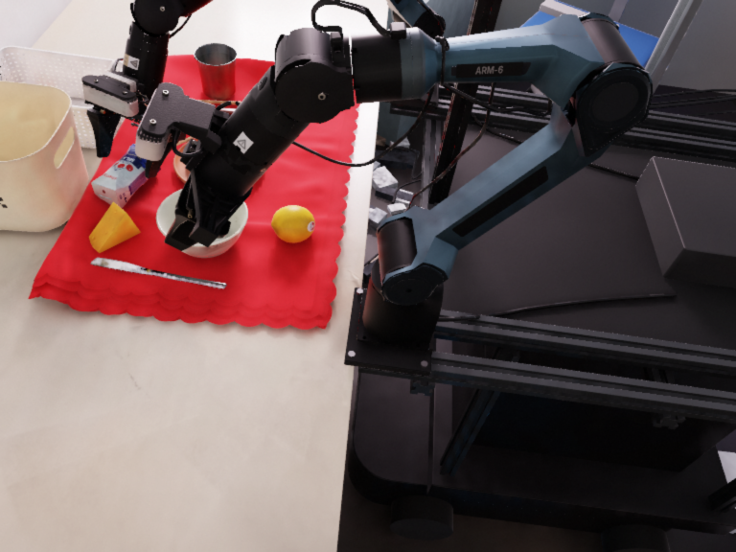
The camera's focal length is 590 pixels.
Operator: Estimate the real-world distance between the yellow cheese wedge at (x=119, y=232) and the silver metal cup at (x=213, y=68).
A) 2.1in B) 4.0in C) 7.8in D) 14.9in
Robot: D
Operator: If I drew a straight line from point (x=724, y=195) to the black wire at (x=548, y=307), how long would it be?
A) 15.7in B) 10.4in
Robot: A
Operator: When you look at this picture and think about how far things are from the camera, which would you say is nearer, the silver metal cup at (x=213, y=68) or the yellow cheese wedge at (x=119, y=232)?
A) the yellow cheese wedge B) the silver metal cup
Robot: A
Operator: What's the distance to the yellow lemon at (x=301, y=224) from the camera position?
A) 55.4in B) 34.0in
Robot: B
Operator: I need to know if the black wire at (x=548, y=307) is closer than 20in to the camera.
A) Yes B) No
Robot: B
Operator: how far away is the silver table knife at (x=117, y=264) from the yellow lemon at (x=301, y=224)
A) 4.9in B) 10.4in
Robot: B
